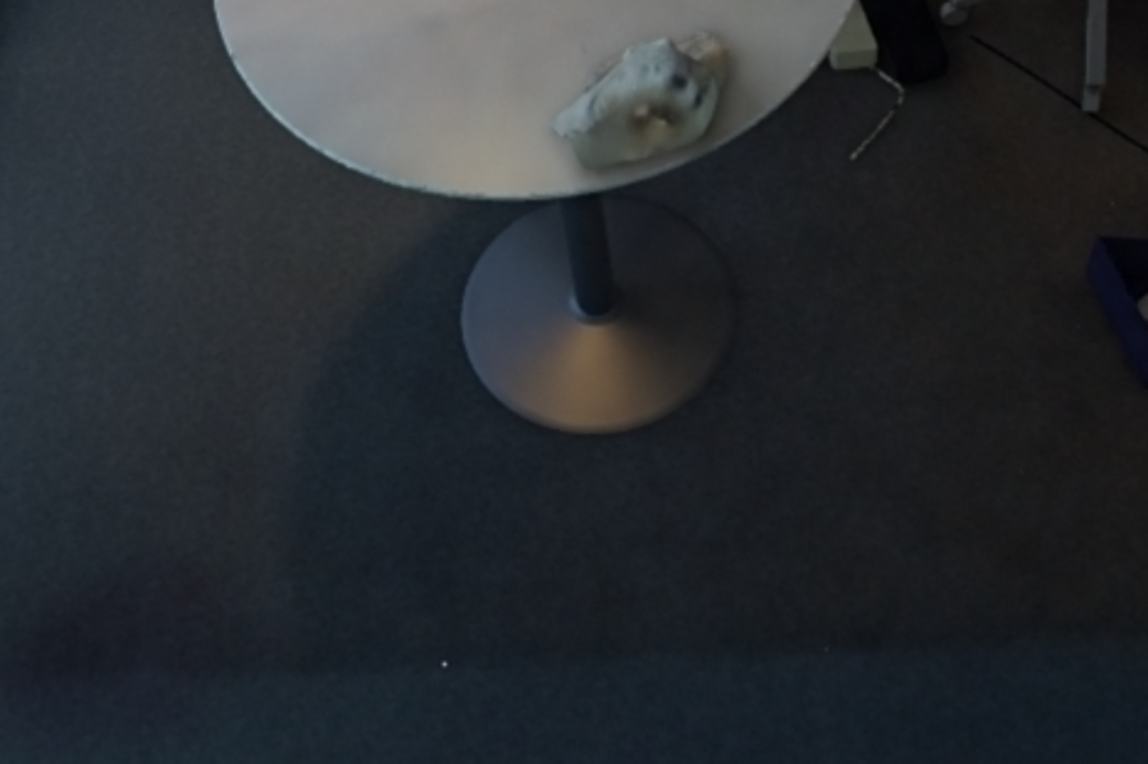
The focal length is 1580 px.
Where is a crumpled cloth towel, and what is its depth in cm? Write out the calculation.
Position in the image: (629, 87)
Edge pixels: (553, 130), (726, 72)
Size in the image = sqrt((726 - 553)^2 + (130 - 72)^2) = 182 px
True size ≈ 23.4 cm
Depth = focal length * true size / size in the image = 1580 * 23.4 / 182 = 203.1 cm
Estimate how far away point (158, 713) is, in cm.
275.6
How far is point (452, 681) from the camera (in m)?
2.728
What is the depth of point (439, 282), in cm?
318.0
